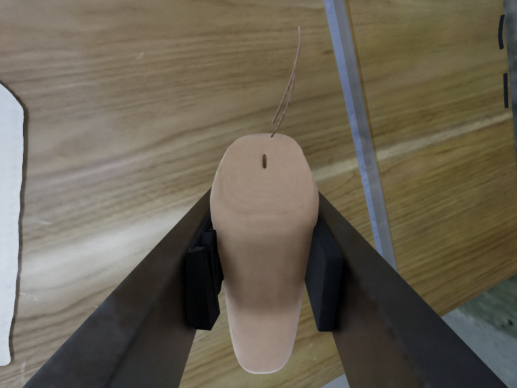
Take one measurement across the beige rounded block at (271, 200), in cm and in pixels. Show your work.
Actual size ≈ 2.6 cm
Opposite edges: (210, 207), (318, 195)
Size in pixels = √((318 − 210)² + (207 − 195)²) = 109 px
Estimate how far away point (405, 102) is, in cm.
22.2
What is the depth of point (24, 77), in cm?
14.0
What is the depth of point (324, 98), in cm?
19.8
